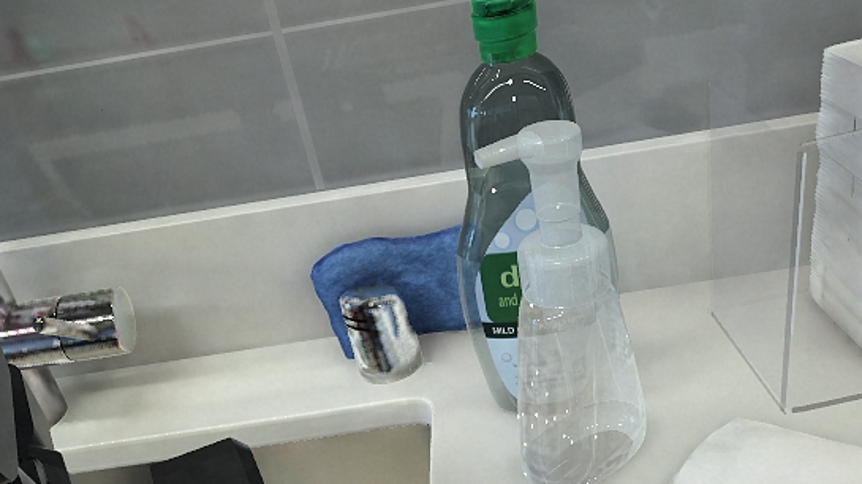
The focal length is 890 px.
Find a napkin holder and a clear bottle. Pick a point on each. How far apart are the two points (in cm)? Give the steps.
Napkin holder: pixel (834, 257), depth ≈ 43.5 cm
Clear bottle: pixel (573, 400), depth ≈ 42.3 cm
Difference in the image plane ≈ 14.6 cm
Depth difference = 43.5 - 42.3 = 1.2 cm
Total distance = sqrt(difference in the image plane^2 + depth difference^2) = sqrt(14.6^2 + 1.2^2) = 14.6 cm
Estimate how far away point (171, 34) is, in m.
0.526
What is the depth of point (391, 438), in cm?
57.2
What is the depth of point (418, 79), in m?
0.545
